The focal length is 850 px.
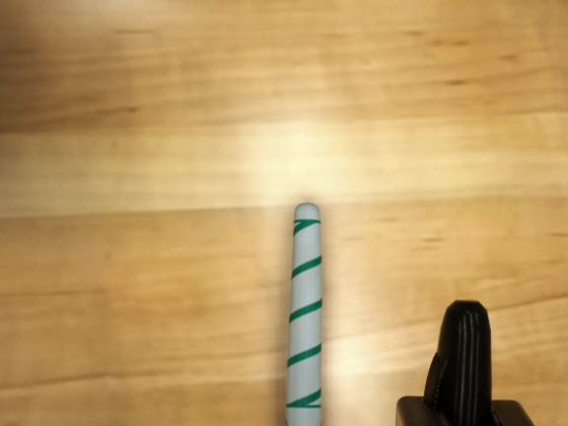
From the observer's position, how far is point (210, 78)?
0.266m

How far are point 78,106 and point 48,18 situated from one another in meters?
0.030

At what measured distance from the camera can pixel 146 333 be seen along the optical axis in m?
0.251

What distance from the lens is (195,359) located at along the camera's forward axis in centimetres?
25.1

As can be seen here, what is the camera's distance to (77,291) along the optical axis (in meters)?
0.252

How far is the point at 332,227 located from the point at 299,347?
3.9cm

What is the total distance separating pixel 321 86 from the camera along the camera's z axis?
10.58 inches

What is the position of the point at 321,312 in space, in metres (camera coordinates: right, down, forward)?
(0.011, 0.029, 0.252)

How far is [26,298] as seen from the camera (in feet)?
0.821

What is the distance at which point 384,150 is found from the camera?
26.7 cm

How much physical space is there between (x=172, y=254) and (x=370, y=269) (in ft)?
0.199

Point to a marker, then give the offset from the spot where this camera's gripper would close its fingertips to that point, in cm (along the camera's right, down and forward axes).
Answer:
(302, 276), offset (-2.7, -2.6, 8.7)

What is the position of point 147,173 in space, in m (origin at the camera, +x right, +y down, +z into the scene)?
(-0.042, -0.012, 0.260)

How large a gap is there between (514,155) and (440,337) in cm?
13.2

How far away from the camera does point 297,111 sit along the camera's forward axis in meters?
0.267
